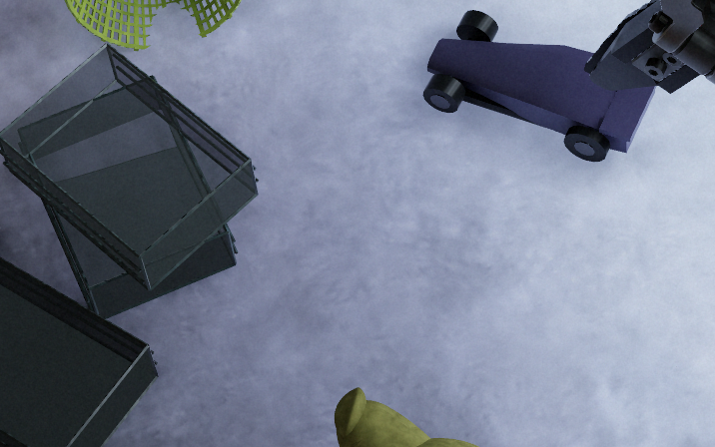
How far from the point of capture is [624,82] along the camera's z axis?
68.0 cm

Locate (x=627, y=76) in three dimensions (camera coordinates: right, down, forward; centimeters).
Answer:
(7.5, -4.1, 67.5)

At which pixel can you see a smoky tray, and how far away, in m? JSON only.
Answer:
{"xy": [14, 357], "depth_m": 0.724}

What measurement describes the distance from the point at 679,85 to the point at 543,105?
89 mm

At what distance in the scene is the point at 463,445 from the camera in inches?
25.38

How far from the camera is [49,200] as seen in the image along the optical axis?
2.368 feet

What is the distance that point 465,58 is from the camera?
2.476 ft

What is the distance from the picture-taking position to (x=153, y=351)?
0.707 m

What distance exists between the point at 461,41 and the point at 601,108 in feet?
0.177

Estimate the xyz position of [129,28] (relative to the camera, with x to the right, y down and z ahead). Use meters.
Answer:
(-0.073, -0.062, 0.777)

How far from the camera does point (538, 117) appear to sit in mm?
743

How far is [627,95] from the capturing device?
735mm

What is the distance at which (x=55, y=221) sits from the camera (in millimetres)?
733

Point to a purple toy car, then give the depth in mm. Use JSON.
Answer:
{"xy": [598, 125], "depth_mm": 733}
